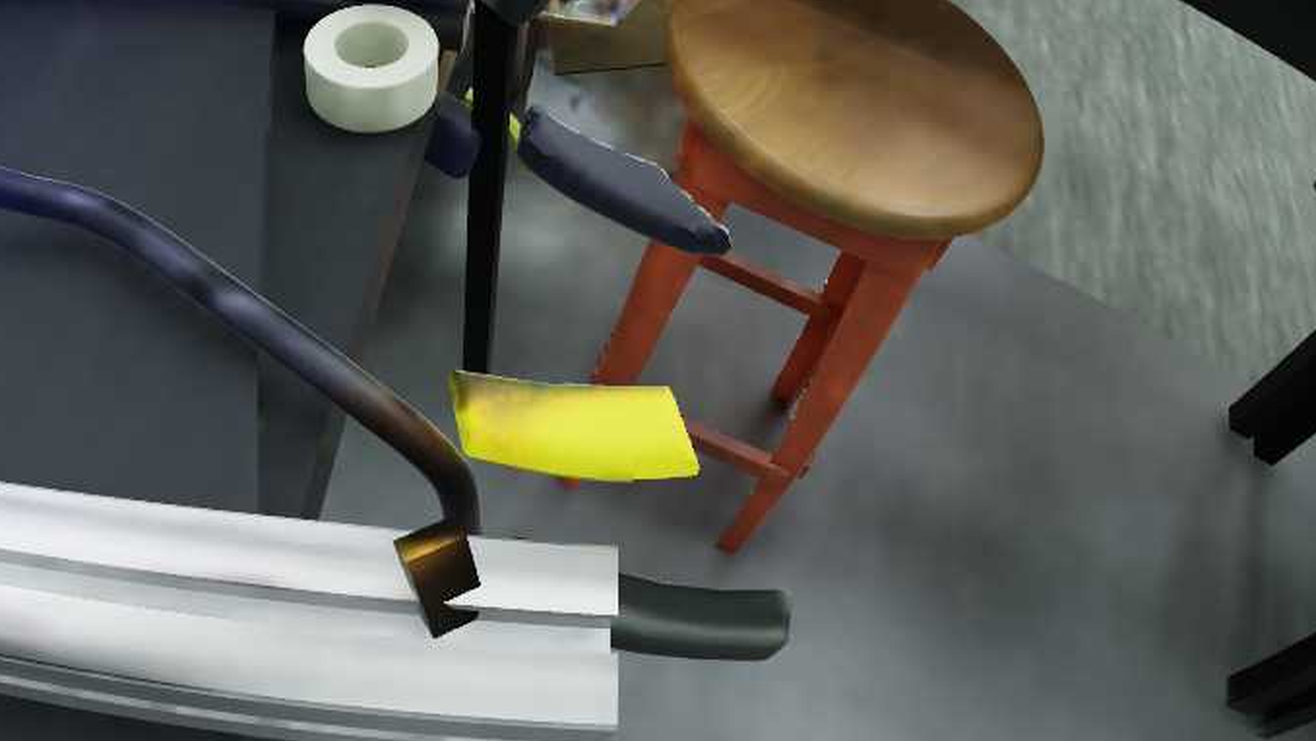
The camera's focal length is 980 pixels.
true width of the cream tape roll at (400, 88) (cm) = 4.3
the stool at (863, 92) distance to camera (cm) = 70.4
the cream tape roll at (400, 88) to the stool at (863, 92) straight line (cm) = 52.8
